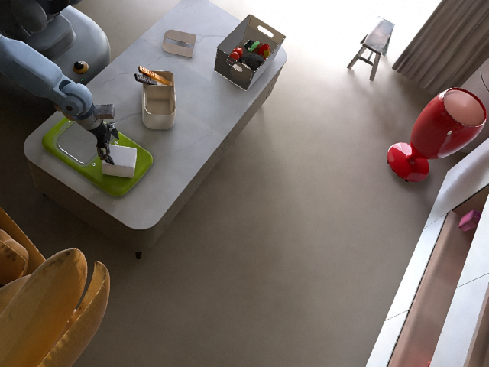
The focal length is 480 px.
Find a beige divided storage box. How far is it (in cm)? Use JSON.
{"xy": [160, 101], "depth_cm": 197.2}
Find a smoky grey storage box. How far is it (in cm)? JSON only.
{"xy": [241, 79], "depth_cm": 206.1}
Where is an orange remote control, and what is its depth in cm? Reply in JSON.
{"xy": [164, 81], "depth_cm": 193.2}
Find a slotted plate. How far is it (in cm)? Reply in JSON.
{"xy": [187, 52], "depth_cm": 212.1}
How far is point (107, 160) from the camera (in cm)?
160.6
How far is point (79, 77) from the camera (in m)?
2.092
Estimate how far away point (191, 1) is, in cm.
229.3
